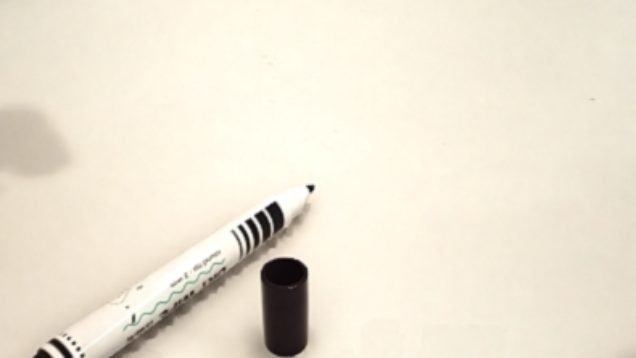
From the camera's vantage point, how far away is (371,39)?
1.479 feet

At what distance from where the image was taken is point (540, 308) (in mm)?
233

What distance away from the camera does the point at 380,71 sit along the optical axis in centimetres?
40.5

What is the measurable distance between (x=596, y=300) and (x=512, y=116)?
0.141 metres

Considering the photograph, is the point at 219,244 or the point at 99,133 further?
the point at 99,133

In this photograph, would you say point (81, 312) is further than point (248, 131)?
No

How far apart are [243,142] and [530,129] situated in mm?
148

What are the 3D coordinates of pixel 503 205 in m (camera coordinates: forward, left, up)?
(0.286, -0.080, -0.012)

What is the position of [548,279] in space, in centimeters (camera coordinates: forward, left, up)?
(24.6, -8.5, -3.7)

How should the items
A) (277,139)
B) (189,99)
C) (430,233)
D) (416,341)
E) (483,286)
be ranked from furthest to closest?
(189,99) → (277,139) → (430,233) → (483,286) → (416,341)

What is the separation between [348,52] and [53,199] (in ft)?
0.725

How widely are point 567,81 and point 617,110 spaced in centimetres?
4.0

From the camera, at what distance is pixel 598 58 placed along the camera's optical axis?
42.2 centimetres

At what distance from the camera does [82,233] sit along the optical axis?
266mm

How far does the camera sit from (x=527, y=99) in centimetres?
37.3

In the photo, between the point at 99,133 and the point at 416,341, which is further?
the point at 99,133

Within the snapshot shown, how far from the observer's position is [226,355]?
21.2cm

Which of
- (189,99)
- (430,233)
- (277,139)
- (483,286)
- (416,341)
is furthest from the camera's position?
(189,99)

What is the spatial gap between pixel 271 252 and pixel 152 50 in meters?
0.231

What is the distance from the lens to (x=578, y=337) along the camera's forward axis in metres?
0.222

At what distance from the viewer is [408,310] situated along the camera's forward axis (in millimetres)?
231

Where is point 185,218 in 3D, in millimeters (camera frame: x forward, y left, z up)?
(275, 57, -17)

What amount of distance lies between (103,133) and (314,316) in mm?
174
